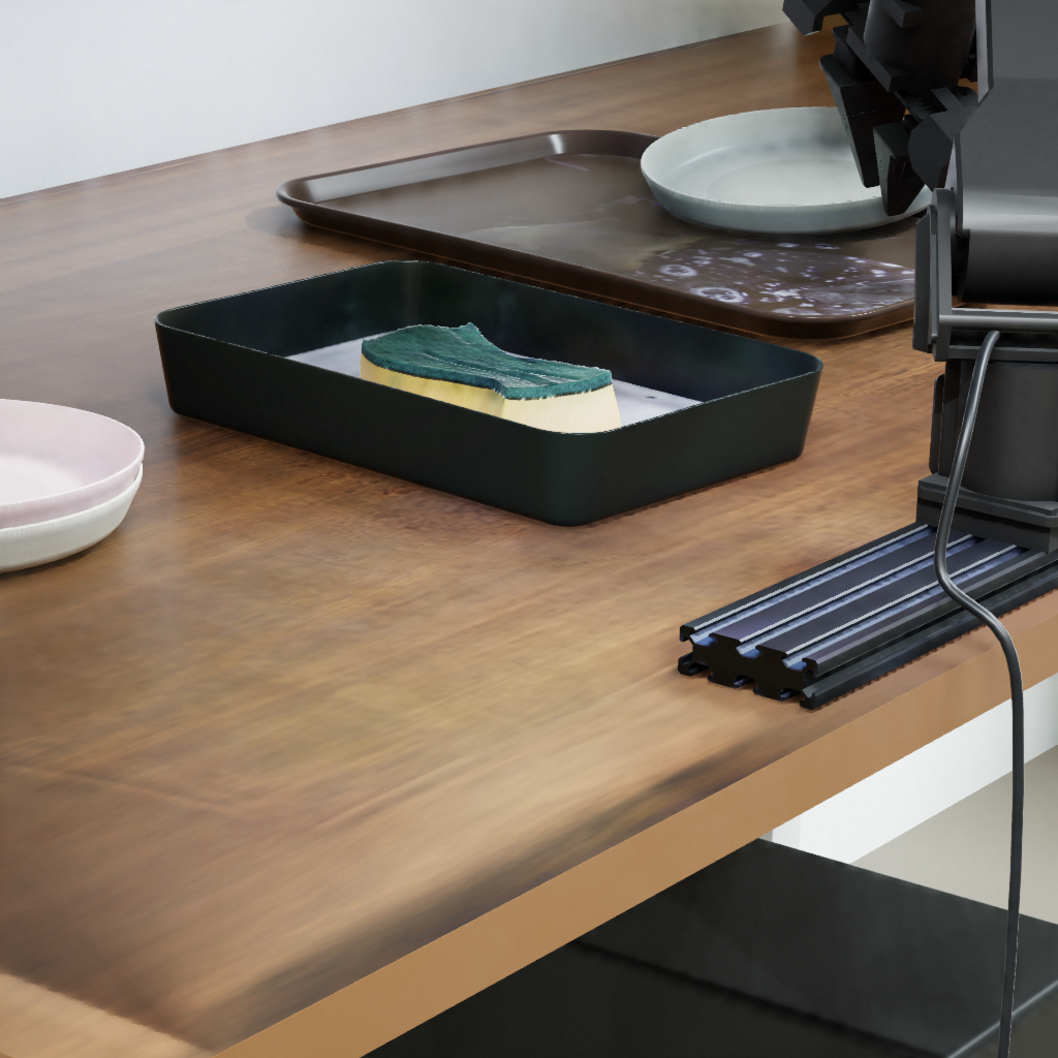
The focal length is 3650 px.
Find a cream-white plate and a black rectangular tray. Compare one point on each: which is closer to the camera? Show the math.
Cream-white plate: at (92, 523), depth ≈ 145.3 cm
Black rectangular tray: at (218, 368), depth ≈ 163.0 cm
Comparison: 145.3 < 163.0
Closer: cream-white plate
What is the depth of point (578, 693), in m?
1.336
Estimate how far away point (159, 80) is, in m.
2.171
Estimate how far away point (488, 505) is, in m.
1.545
